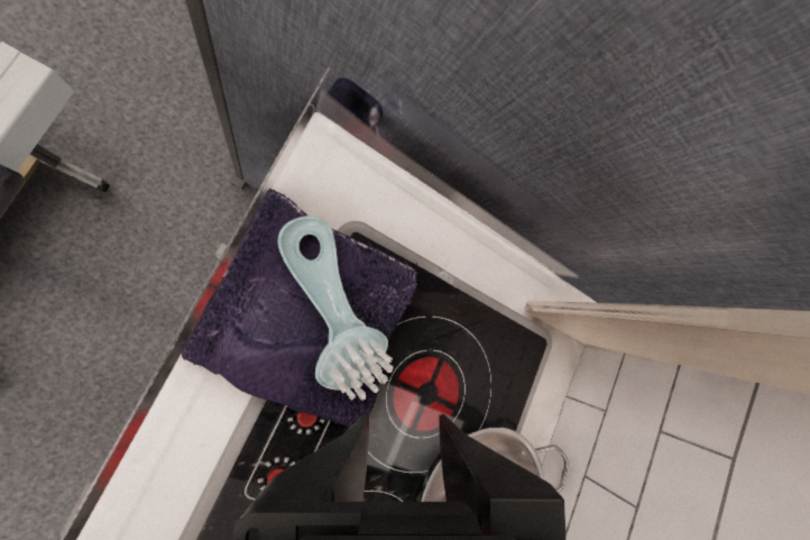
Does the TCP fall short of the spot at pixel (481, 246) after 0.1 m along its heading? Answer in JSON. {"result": false}
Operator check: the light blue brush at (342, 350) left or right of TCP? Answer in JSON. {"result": "left"}
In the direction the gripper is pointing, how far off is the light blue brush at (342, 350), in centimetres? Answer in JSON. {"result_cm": 0.6}
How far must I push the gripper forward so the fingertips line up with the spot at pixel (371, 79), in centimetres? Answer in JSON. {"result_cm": 9.1}
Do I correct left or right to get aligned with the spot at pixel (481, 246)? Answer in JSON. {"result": "right"}
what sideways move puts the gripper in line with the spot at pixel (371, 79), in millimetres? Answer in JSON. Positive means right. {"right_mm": -26}
